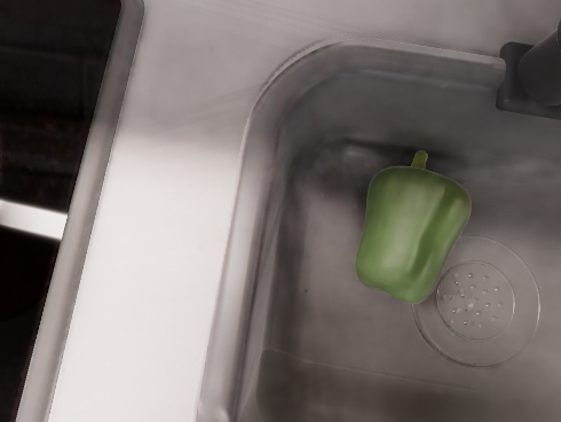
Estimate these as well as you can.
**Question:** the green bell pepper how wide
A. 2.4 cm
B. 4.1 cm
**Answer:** B

